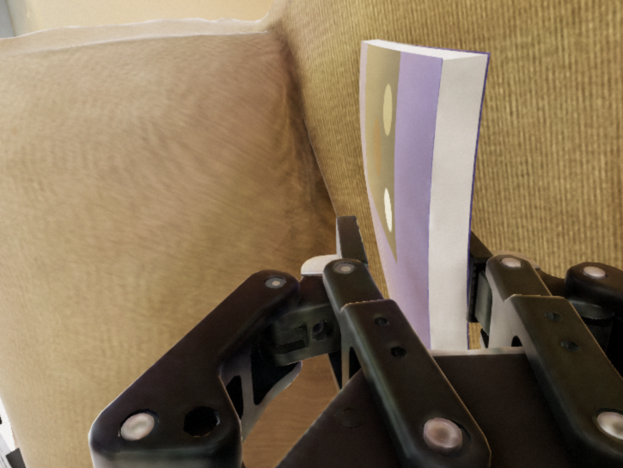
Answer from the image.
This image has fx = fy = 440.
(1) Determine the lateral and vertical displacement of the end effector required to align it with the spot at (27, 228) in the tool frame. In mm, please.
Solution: Move 225 millimetres to the left and 53 millimetres down.
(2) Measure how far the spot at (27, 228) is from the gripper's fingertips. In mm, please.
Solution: I'd put it at 265 millimetres.
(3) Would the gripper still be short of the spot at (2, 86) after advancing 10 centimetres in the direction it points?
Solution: Yep.
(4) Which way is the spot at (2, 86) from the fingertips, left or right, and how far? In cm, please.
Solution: Approximately 24.0 centimetres to the left.
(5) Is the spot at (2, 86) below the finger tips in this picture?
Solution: Nope.
